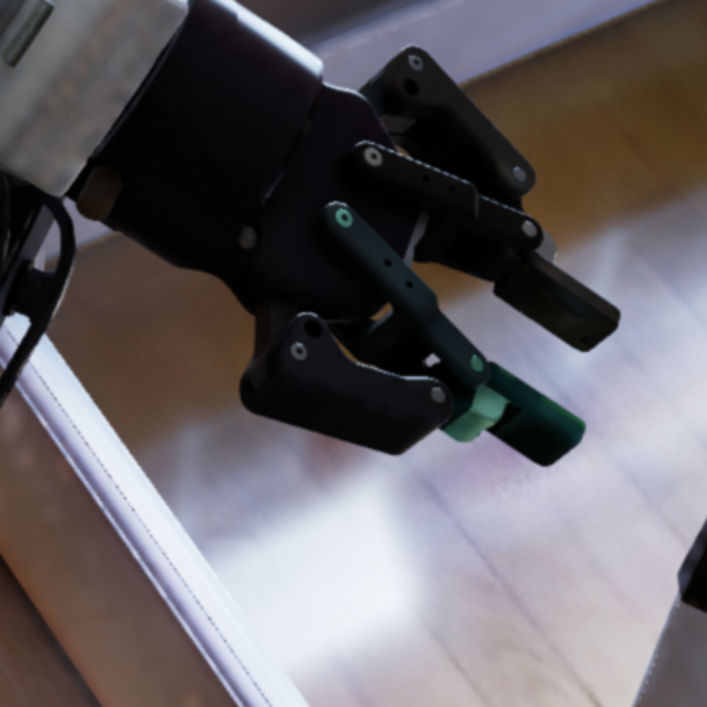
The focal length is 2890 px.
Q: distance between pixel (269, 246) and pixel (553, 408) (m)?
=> 0.10m.
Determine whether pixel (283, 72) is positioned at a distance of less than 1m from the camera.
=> Yes.
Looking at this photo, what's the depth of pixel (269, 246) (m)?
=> 0.84m.
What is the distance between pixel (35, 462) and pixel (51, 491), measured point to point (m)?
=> 0.02m.
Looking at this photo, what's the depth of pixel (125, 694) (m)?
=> 1.76m.
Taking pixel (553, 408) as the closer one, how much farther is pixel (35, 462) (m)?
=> 0.86m.
